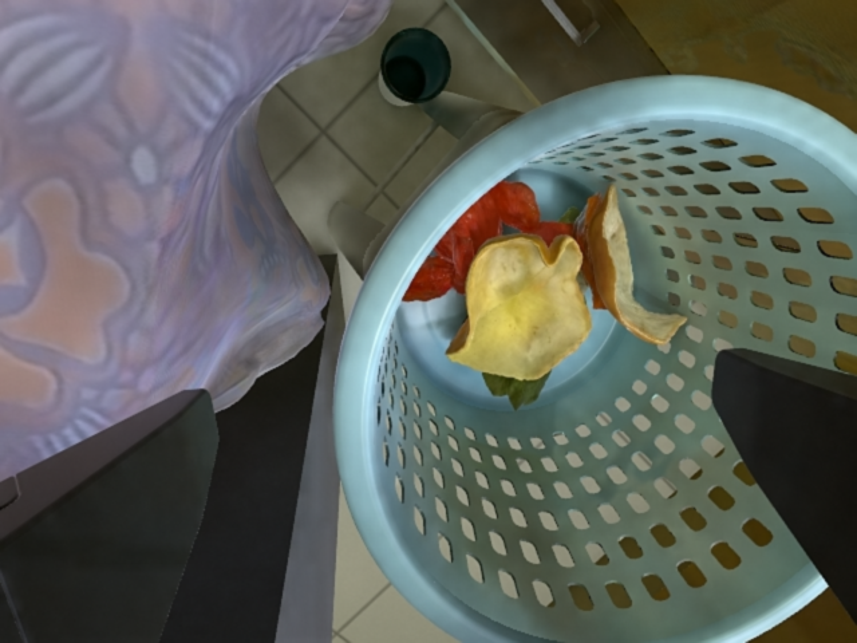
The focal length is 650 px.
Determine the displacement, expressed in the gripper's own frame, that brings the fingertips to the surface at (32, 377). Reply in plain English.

The TCP reaches the surface at (32, 377) after a tool-frame translation of 124 millimetres left, 35 millimetres down and 89 millimetres forward.

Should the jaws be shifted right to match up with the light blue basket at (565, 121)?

Yes

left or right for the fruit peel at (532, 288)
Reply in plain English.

The fruit peel at (532, 288) lies to the gripper's right.

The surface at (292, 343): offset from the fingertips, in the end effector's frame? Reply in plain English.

The TCP reaches the surface at (292, 343) after a tool-frame translation of 75 millimetres left, 105 millimetres down and 275 millimetres forward.

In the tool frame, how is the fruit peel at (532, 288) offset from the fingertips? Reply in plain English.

The hand-frame displacement from the fingertips to the fruit peel at (532, 288) is 88 millimetres right, 91 millimetres down and 334 millimetres forward.

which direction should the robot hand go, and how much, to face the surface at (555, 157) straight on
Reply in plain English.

To line the gripper up with the surface at (555, 157), it should move 93 millimetres right and 2 millimetres up.

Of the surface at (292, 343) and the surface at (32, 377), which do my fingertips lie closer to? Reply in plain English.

The hand is nearer to either the surface at (292, 343) or the surface at (32, 377), and that one is the surface at (32, 377).

